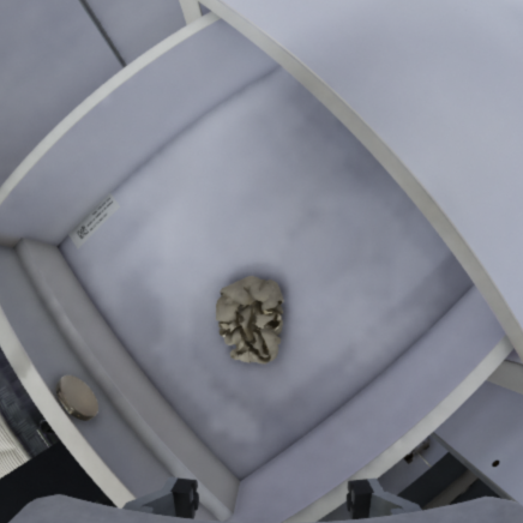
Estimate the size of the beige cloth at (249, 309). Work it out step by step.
Actual size ≈ 8.6 cm
Opposite edges: (247, 362), (251, 276)
Apparent size = √((251 − 247)² + (362 − 276)²) = 86 px
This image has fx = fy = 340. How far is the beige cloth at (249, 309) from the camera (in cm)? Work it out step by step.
Depth = focal length × actual size ÷ apparent size = 340 × 8.6 ÷ 86 = 34.0 cm
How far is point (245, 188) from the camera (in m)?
0.362
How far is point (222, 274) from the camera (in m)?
0.361
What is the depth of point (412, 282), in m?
0.361
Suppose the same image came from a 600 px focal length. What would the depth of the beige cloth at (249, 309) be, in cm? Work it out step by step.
Depth = focal length × actual size ÷ apparent size = 600 × 8.6 ÷ 86 = 60.0 cm
